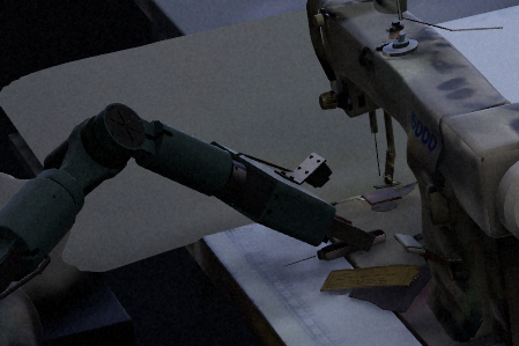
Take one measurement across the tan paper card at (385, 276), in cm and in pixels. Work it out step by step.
Real span ≈ 9.3 cm
Edge pixels: (325, 280), (419, 274)
Span in the image = √((419 − 325)² + (280 − 274)²) = 94 px
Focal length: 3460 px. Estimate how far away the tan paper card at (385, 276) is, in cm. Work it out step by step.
Depth = focal length × real span ÷ span in the image = 3460 × 9.3 ÷ 94 = 342.3 cm
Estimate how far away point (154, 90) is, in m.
3.90
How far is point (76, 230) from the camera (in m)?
3.58
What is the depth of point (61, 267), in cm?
430.0
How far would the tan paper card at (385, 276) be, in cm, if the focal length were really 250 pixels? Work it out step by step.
Depth = focal length × real span ÷ span in the image = 250 × 9.3 ÷ 94 = 24.7 cm
